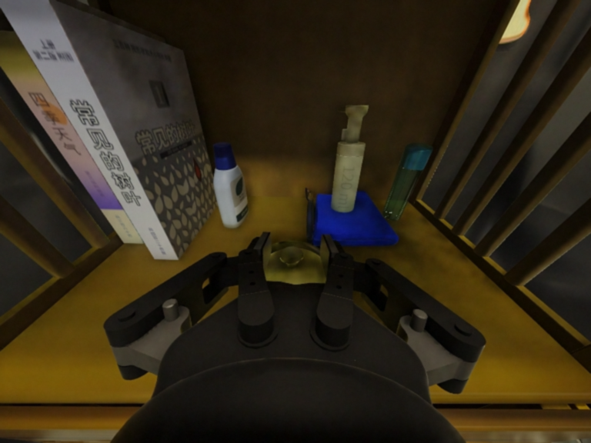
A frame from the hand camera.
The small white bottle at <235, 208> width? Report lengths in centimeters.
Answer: 5.3 centimeters
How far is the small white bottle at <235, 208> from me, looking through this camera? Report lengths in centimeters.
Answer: 30.0 centimeters
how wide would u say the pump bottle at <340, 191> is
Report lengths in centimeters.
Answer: 4.4 centimeters
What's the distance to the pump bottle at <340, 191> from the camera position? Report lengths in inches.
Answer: 13.1 inches
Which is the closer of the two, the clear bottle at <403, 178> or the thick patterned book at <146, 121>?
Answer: the thick patterned book
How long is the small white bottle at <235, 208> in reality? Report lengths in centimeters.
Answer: 10.2 centimeters
